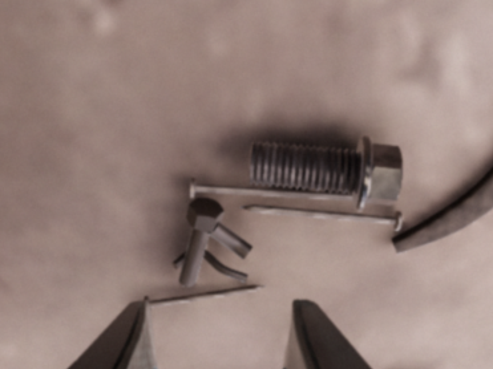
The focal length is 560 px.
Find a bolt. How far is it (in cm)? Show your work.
Pixel: (312, 170)
Edge pixels: (248, 172), (402, 172)
Apparent span = 402 - 248 = 154 px
Real span: about 2.8 cm
Distance from the camera = focal length * real span / apparent span = 560 * 2.8 / 154 = 10.2 cm
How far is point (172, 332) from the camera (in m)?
0.13
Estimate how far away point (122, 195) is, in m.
0.11
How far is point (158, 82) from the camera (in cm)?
10.2
